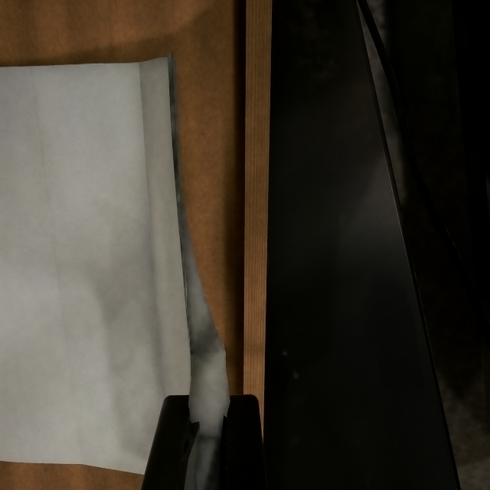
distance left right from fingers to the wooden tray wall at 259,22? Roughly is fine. 1cm right.
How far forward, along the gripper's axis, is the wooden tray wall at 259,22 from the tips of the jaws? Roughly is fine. Approx. 8cm.
